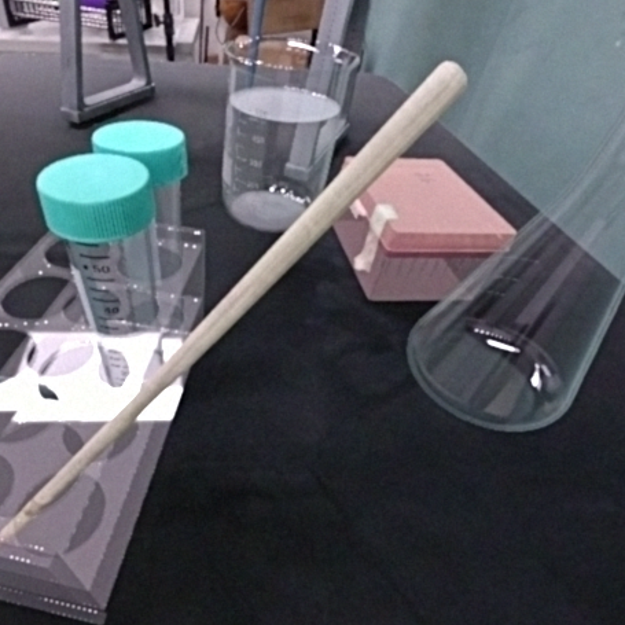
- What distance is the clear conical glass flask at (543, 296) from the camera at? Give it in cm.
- 19.3 cm.
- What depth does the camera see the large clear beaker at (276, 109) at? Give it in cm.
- 27.9 cm.
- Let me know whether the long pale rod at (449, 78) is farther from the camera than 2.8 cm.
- Yes.
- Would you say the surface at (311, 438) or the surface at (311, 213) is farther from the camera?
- The surface at (311, 438).
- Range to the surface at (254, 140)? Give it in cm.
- 29.2 cm.
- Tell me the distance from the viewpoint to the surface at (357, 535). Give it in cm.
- 17.0 cm.
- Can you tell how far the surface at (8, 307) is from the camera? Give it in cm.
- 22.0 cm.
